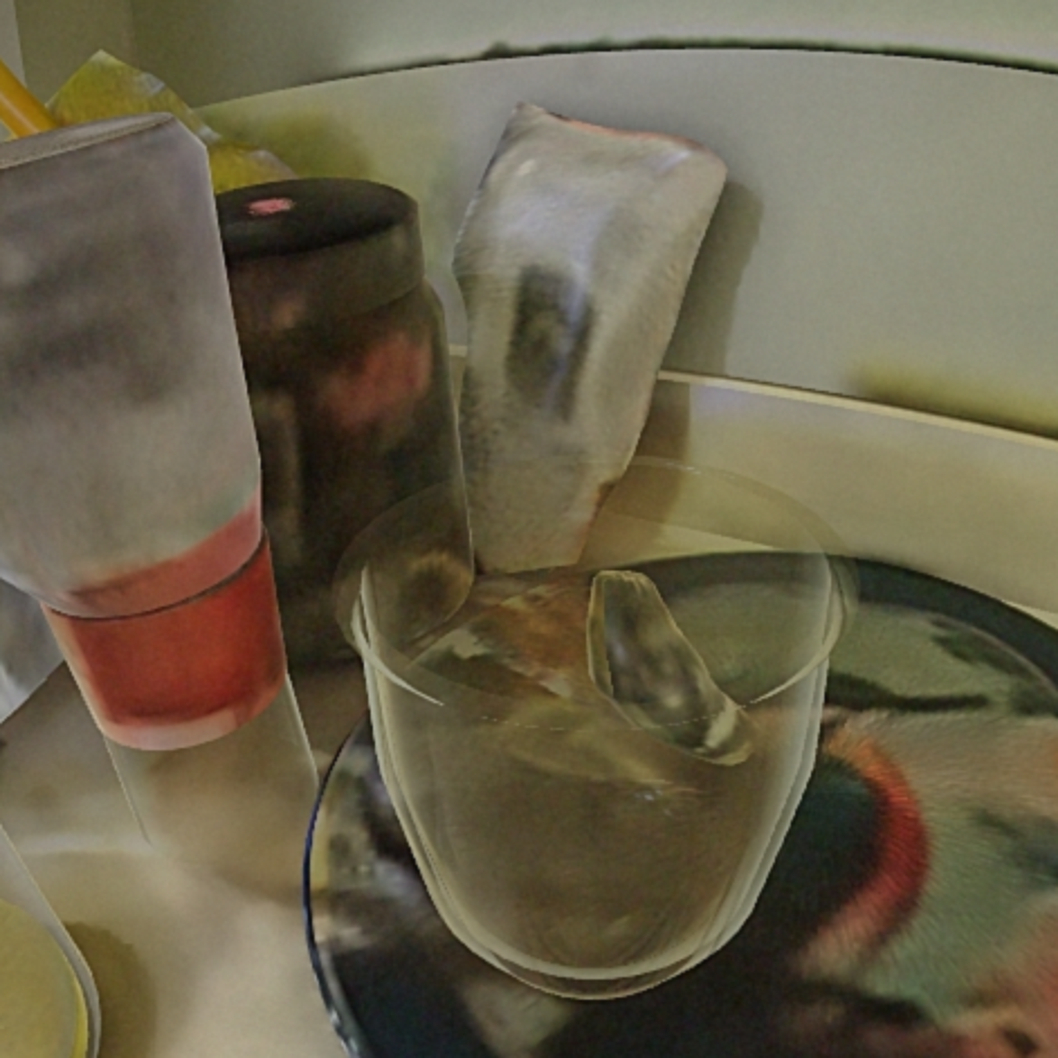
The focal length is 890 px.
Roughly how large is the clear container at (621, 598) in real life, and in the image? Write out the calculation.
Actual span ≈ 8.4 cm
Edge pixels: (555, 456), (703, 958)
Apparent span = √((703 − 555)² + (958 − 456)²) = 523 px
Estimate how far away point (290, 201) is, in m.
0.206
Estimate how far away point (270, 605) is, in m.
0.167
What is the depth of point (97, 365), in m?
0.122
